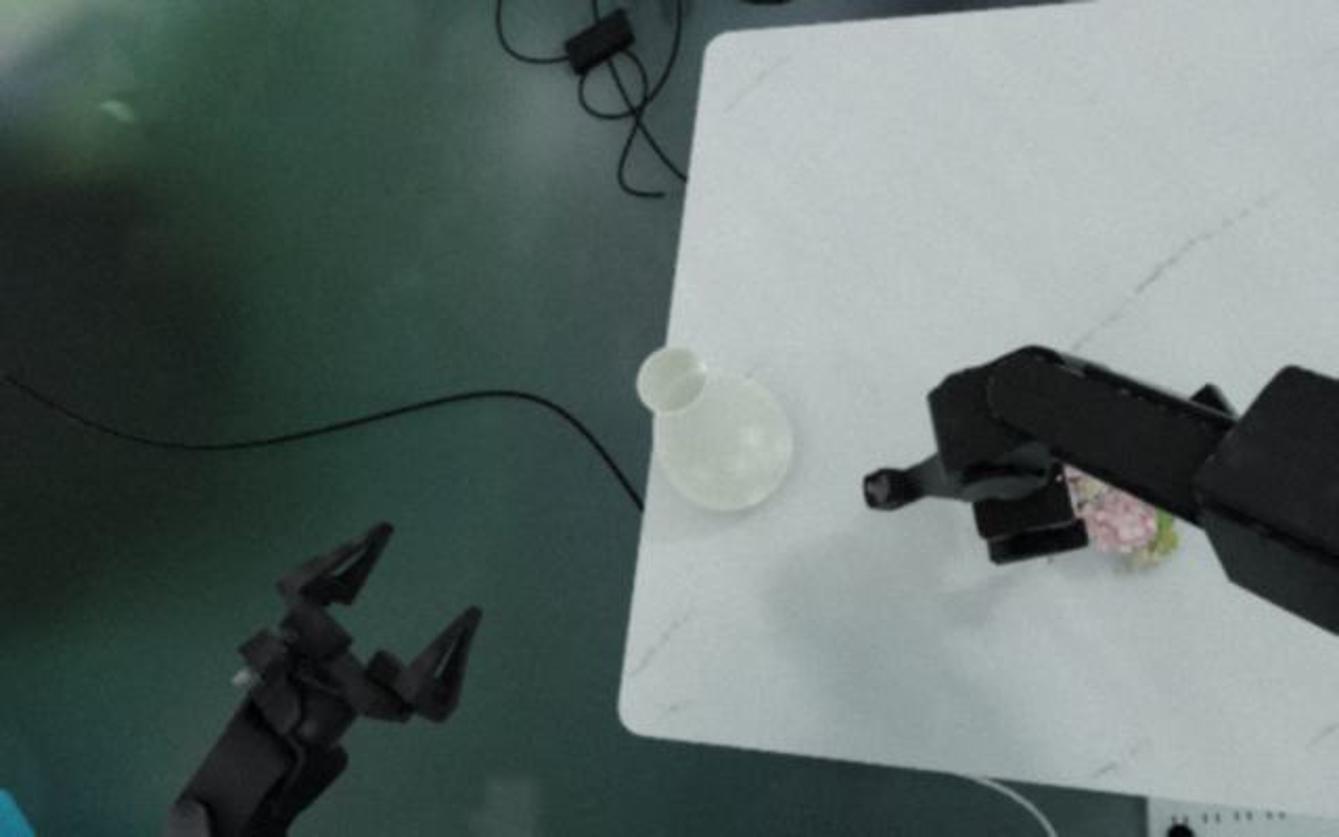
The range from the camera to the vase is 89 centimetres.
The distance from the camera to the black charger comes out to 211 centimetres.
The actual distance between the vase located at x=747, y=436 and the black charger located at x=597, y=36 is close to 143 centimetres.
The vase measures 11 centimetres across.
